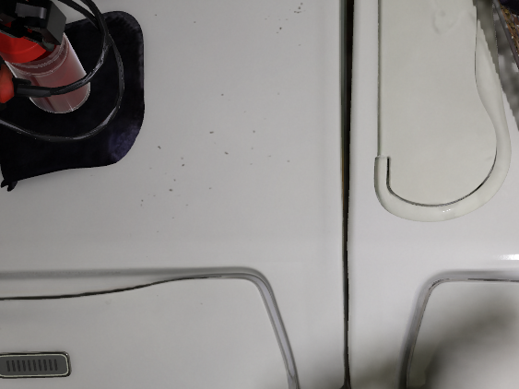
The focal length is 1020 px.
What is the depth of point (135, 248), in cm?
107.6
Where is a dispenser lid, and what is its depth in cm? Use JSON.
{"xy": [420, 114], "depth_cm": 105.8}
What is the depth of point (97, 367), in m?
1.11
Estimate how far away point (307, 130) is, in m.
1.08
